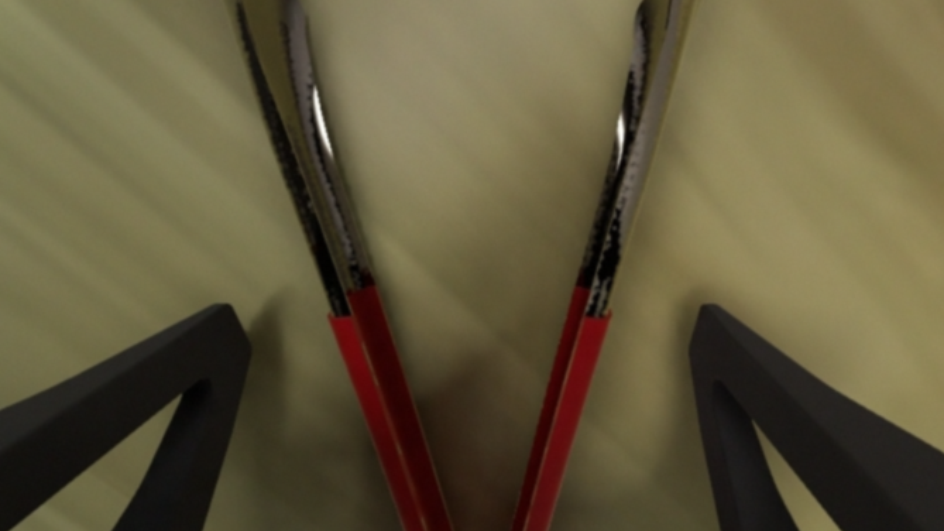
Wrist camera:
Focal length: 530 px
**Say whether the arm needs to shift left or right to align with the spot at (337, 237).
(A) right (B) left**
B

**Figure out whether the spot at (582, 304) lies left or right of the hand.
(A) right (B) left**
A

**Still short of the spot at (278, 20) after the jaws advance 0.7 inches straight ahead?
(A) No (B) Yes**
B

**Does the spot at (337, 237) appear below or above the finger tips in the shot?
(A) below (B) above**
B

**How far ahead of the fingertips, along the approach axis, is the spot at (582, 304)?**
1.2 centimetres

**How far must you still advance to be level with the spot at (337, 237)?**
1.7 centimetres

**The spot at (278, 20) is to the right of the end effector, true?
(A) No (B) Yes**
A

